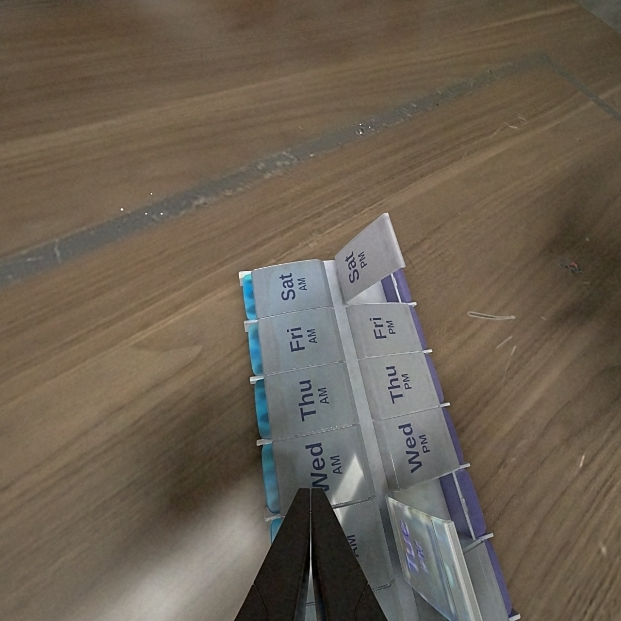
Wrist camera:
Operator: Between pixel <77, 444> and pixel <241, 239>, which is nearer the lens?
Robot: pixel <77, 444>
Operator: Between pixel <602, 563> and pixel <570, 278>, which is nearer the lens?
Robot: pixel <602, 563>
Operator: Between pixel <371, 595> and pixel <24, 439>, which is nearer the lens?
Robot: pixel <371, 595>
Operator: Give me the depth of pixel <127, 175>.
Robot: roughly 0.207 metres
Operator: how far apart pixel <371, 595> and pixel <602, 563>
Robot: roughly 0.202 metres
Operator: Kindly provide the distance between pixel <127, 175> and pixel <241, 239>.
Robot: roughly 0.097 metres
